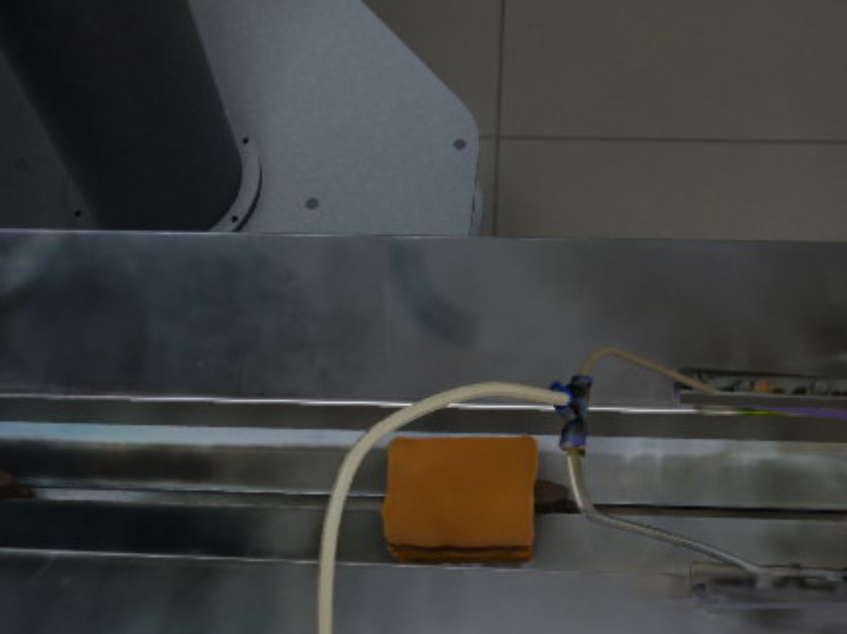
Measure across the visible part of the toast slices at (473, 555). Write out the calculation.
Actual size ~ 8.4 cm
Opposite edges: (390, 553), (531, 557)
Size in the image = sqrt((531 - 390)**2 + (557 - 553)**2) = 141 px
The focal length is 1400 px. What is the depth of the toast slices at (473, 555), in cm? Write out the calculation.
Distance = focal length * actual size / size in the image = 1400 * 8.4 / 141 = 83.4 cm
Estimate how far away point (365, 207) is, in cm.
138.2
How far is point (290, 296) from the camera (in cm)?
86.6
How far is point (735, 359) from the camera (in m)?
0.841
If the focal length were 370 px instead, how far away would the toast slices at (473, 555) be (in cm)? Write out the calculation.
Distance = focal length * actual size / size in the image = 370 * 8.4 / 141 = 22.0 cm
